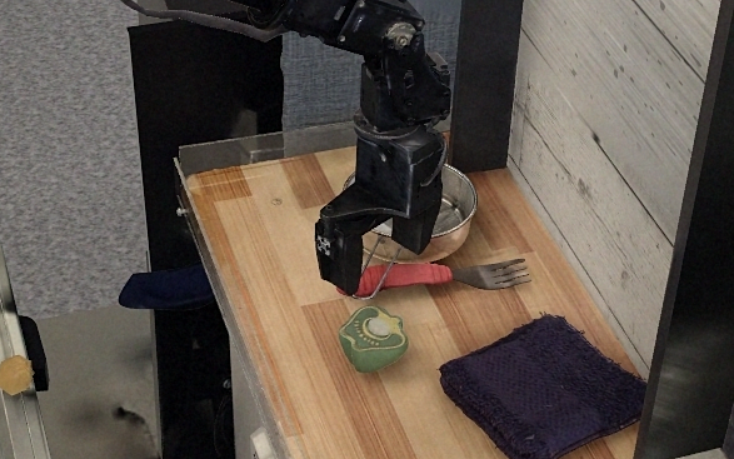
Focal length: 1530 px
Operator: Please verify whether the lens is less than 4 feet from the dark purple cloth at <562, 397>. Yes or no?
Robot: Yes.
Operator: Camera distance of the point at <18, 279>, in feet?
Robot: About 6.0 feet.
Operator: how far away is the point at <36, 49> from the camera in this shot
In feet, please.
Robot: About 7.3 feet.
